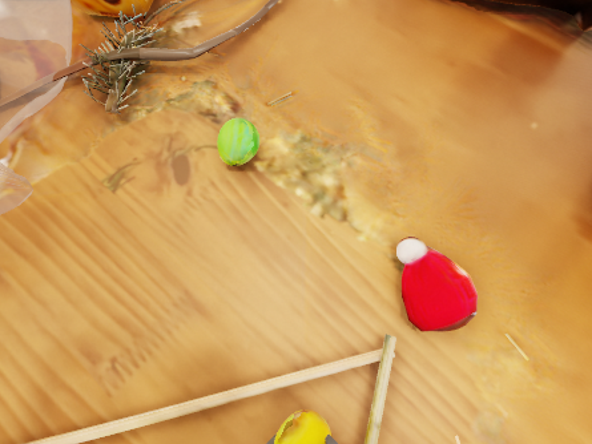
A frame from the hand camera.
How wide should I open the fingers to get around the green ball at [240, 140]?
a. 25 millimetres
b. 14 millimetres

a. 25 millimetres

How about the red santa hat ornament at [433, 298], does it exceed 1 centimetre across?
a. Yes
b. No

a. Yes

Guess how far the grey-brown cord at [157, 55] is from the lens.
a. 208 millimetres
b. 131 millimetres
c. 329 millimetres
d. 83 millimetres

a. 208 millimetres

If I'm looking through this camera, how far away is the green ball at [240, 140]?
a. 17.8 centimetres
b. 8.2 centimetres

a. 17.8 centimetres

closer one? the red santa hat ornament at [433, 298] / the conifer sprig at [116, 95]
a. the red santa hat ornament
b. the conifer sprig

a. the red santa hat ornament

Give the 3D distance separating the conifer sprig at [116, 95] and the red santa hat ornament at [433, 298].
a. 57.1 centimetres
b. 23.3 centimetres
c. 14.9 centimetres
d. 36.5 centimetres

b. 23.3 centimetres

